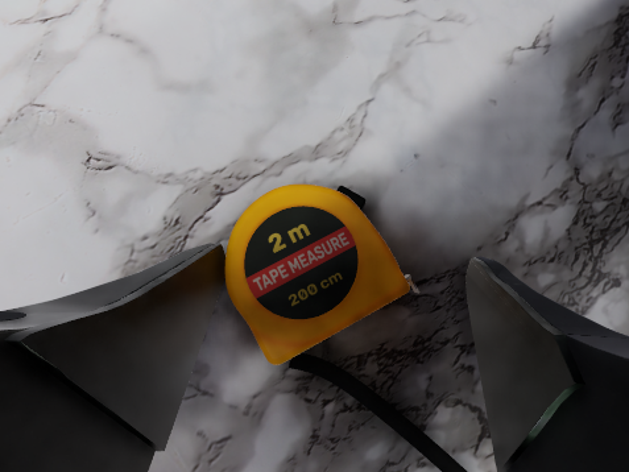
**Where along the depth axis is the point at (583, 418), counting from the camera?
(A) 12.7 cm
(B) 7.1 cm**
(B) 7.1 cm

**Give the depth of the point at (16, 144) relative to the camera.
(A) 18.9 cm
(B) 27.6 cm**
(A) 18.9 cm

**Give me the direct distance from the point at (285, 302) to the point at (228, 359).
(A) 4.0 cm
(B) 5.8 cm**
(A) 4.0 cm

